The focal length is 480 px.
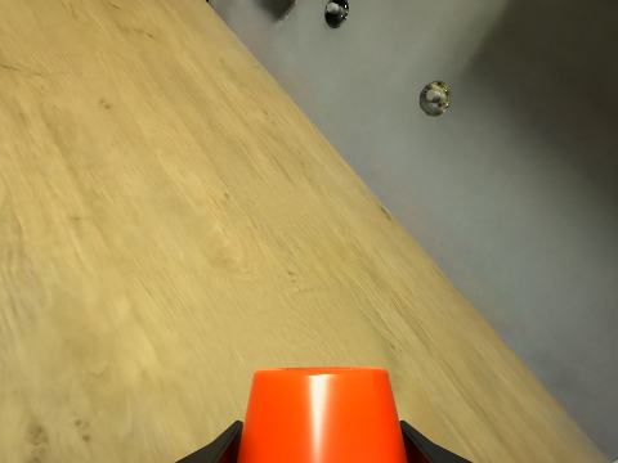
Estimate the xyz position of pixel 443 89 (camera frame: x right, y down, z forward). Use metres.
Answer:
(0.287, -0.303, 1.027)

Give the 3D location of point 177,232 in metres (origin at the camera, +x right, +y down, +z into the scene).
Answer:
(-0.133, 0.001, 0.484)

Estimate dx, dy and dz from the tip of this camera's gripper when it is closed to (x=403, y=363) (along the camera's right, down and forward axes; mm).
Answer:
(94, 57, 314)

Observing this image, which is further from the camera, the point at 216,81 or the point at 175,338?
the point at 216,81

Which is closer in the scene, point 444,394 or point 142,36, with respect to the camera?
point 444,394

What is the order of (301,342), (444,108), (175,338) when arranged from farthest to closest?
(444,108) → (301,342) → (175,338)

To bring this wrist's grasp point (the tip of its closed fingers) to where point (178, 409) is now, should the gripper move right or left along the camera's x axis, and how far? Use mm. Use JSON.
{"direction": "left", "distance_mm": 102}

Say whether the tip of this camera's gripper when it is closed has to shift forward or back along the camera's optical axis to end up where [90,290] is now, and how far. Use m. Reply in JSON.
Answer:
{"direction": "forward", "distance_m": 0.199}

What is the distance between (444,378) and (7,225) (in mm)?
444

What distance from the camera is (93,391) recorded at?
1.097 ft

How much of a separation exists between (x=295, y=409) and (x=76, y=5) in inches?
30.52

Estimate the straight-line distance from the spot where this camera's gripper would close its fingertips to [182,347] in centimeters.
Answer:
22.9

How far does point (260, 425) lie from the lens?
6.31 inches

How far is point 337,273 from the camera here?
1.844ft

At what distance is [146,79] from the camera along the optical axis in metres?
0.67

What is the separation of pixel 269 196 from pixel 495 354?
0.34 meters

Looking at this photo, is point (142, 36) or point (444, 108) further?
point (444, 108)

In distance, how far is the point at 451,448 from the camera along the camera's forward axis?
1.488 feet

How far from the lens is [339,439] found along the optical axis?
0.15m

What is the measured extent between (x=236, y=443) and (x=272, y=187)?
18.55 inches

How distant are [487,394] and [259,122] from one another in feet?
1.59

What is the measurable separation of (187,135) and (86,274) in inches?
10.67

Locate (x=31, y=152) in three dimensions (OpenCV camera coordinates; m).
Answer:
(-0.269, -0.077, 0.467)

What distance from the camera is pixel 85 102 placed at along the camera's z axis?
565 millimetres

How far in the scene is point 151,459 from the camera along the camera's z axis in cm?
32.1

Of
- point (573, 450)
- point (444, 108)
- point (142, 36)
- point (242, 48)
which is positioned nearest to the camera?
point (573, 450)

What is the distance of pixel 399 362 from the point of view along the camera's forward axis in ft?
1.66
